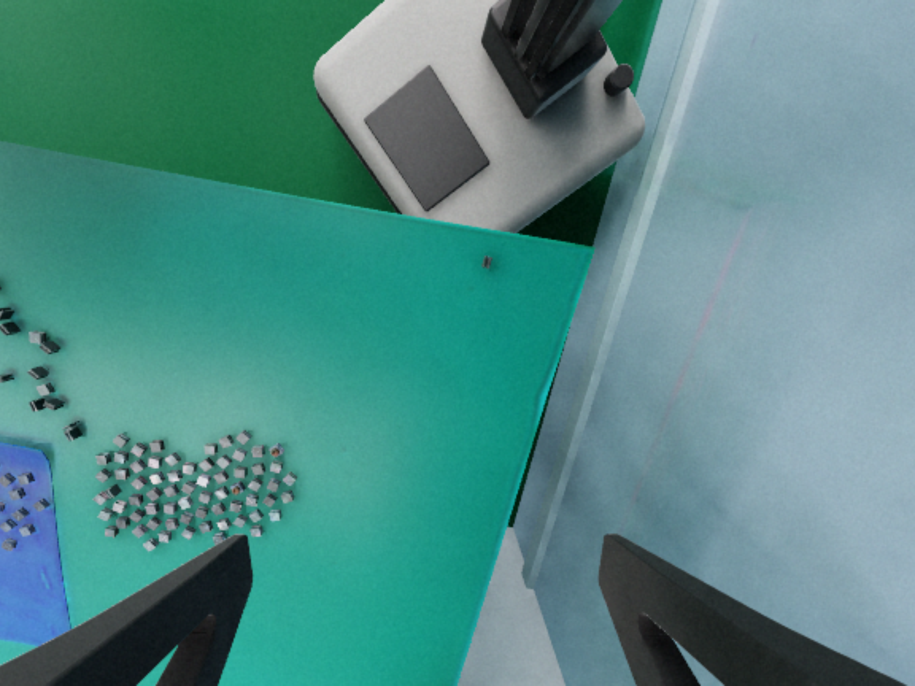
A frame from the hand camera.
if the hand moves 5 centimetres straight ahead, does it still fall short of pixel [378, 404]
(Y/N)

Y

Give me the depth of pixel [38, 537]. (in cm)

21.5 centimetres

How far left/right must the TCP travel to sit in line with pixel [378, 404] (cm)?

Left by 2.4 centimetres

What left-right shift would put the TCP in line with pixel [38, 537] (cm)?

Left by 23.3 centimetres

